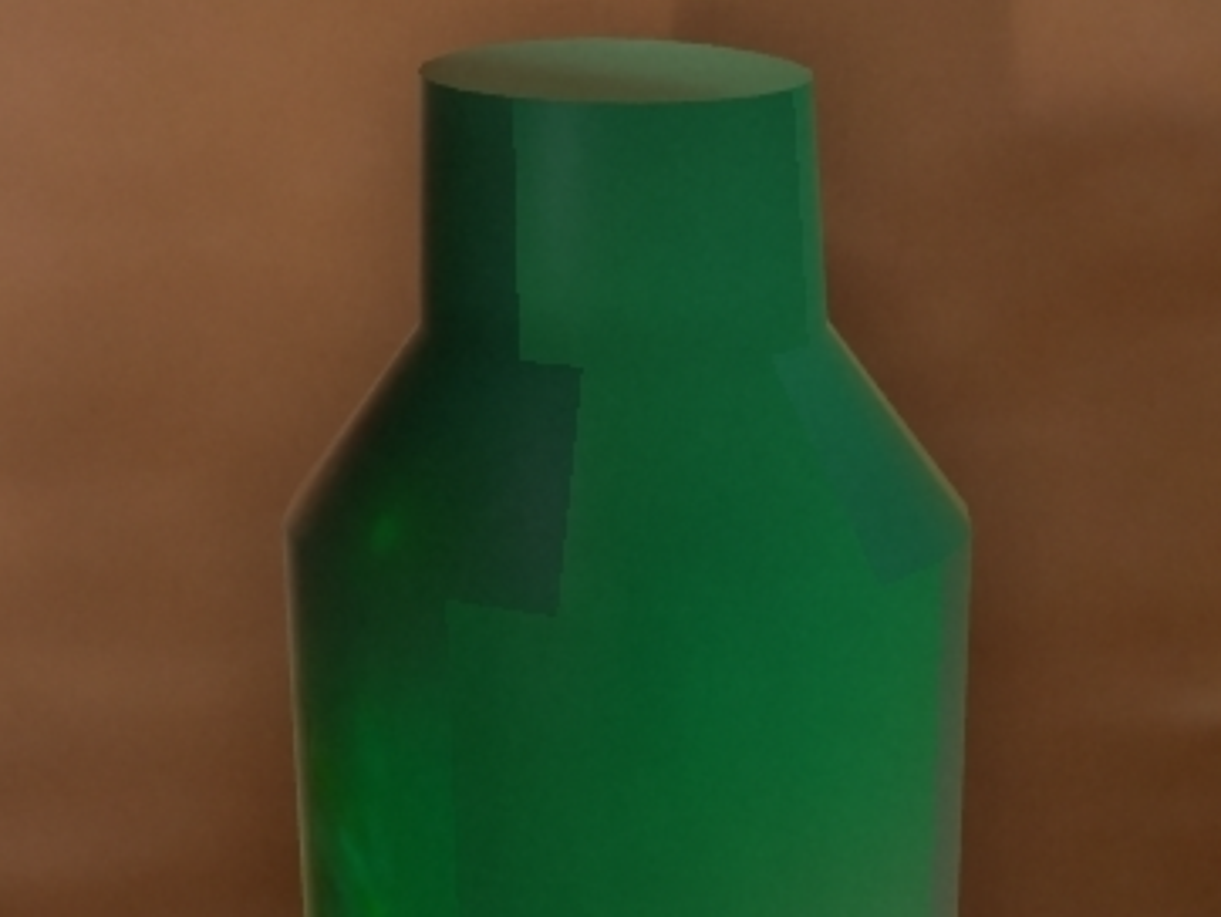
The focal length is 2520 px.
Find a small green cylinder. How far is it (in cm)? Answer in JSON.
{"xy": [652, 679], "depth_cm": 9.1}
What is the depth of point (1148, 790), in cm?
13.1
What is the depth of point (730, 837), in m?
0.094
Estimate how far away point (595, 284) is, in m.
0.092
